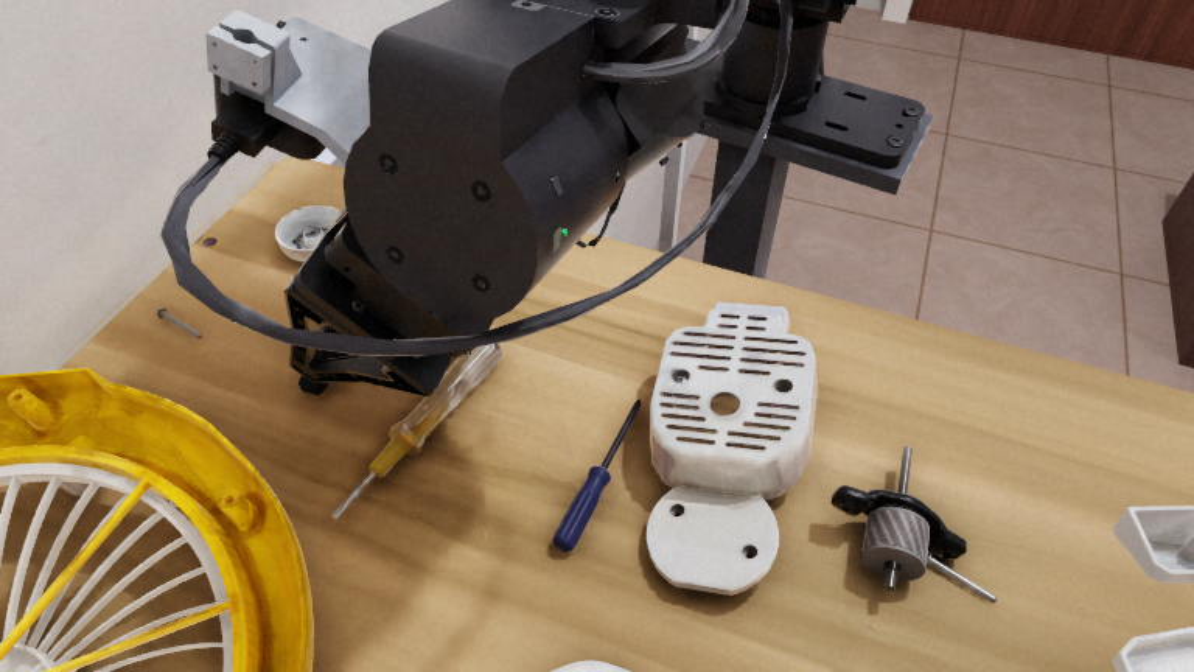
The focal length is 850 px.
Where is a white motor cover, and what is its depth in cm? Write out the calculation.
Pixel: (709, 507)
Opposite edges: (650, 439), (809, 457)
Apparent span = √((809 - 650)² + (457 - 439)²) = 160 px
Real span ≈ 6.9 cm
Distance = focal length · real span / apparent span = 850 · 6.9 / 160 = 36.7 cm
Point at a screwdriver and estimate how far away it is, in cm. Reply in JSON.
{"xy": [423, 416], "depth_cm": 38.4}
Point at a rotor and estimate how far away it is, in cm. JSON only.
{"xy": [911, 523], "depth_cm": 33.7}
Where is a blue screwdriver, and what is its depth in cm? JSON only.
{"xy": [590, 495], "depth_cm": 36.2}
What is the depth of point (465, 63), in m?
0.188
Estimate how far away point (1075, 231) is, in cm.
189.9
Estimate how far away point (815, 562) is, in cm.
35.2
